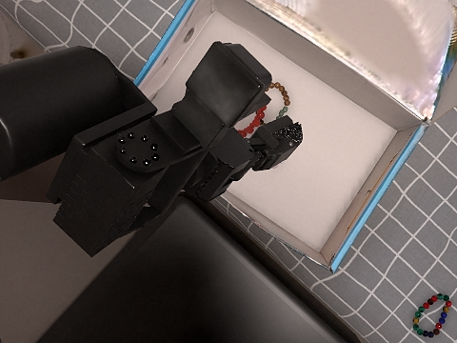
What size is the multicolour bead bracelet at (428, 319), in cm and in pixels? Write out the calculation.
Physical size ≈ 6.9 cm
Edges: (422, 335), (440, 293)
Apparent size = √((440 - 422)² + (335 - 293)²) = 46 px
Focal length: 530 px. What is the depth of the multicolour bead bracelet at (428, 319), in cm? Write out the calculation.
Distance = focal length × physical size / apparent size = 530 × 6.9 / 46 = 79.5 cm
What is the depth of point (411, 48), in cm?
77.0
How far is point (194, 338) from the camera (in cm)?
110.7
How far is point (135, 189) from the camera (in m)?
0.364
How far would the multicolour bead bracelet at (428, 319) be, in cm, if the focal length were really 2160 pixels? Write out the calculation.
Distance = focal length × physical size / apparent size = 2160 × 6.9 / 46 = 324.0 cm
